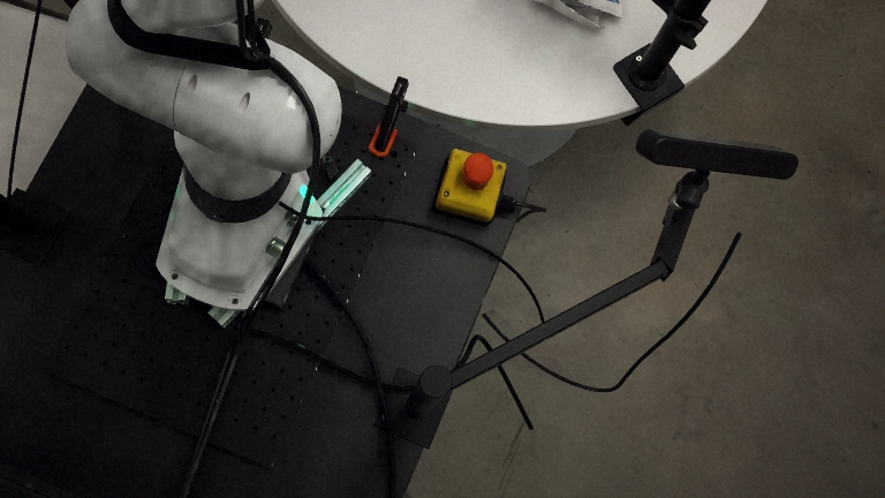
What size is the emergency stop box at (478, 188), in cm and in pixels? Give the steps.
Actual size: about 10.3 cm
Edge pixels: (439, 177), (514, 199)
Size in the image = sqrt((514 - 439)^2 + (199 - 177)^2) = 78 px
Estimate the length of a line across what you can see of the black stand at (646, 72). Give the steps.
Actual size: about 9.1 cm
Edge pixels: (630, 54), (670, 99)
Size in the image = sqrt((670 - 630)^2 + (99 - 54)^2) = 60 px
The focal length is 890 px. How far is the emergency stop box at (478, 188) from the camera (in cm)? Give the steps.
Depth = focal length * actual size / size in the image = 890 * 10.3 / 78 = 117.5 cm
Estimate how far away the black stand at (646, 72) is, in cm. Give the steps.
Depth = focal length * actual size / size in the image = 890 * 9.1 / 60 = 135.0 cm
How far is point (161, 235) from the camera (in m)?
1.129
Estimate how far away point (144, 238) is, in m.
1.127
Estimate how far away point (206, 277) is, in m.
1.047
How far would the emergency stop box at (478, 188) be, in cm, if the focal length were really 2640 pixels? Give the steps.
Depth = focal length * actual size / size in the image = 2640 * 10.3 / 78 = 348.6 cm
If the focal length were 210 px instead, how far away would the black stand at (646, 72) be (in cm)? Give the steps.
Depth = focal length * actual size / size in the image = 210 * 9.1 / 60 = 31.9 cm
